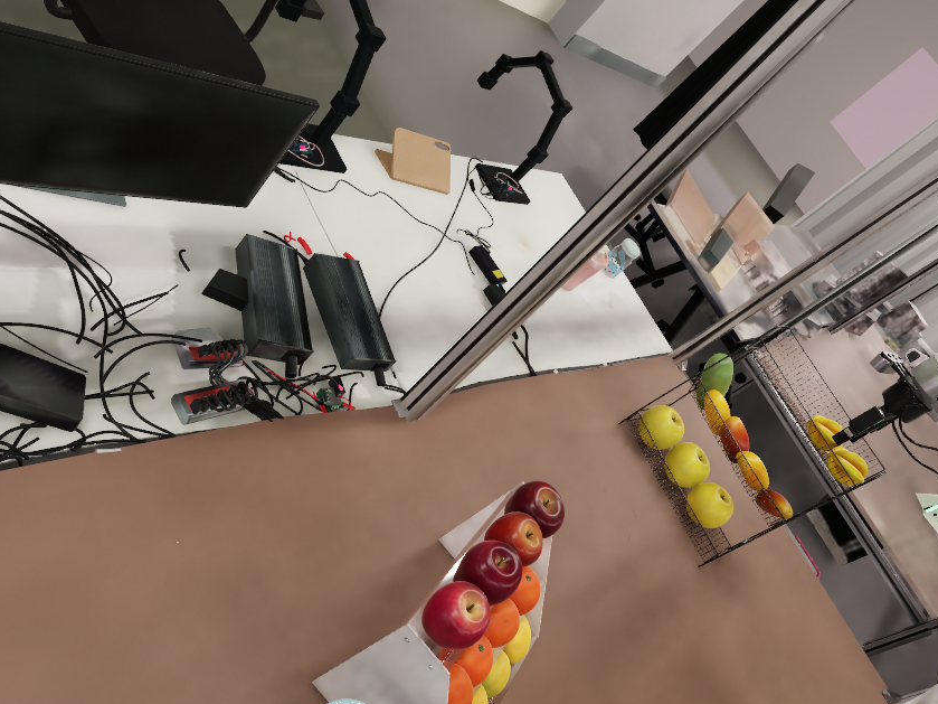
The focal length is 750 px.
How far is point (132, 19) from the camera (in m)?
1.89
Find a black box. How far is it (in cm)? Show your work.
Pixel: (64, 394)
Edge pixels: (7, 412), (29, 353)
Apparent size = √((29 − 7)² + (412 − 353)²) = 63 px
Actual size ≈ 8.0 cm
Distance = focal length × actual size ÷ apparent size = 750 × 8.0 ÷ 63 = 95.2 cm
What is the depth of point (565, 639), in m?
1.37
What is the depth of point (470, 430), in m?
1.51
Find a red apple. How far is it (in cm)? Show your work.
Pixel: (449, 622)
Edge pixels: (432, 641), (481, 591)
Apparent size = √((481 − 432)² + (641 − 591)²) = 70 px
Actual size ≈ 8.4 cm
Distance = focal length × actual size ÷ apparent size = 750 × 8.4 ÷ 70 = 90.0 cm
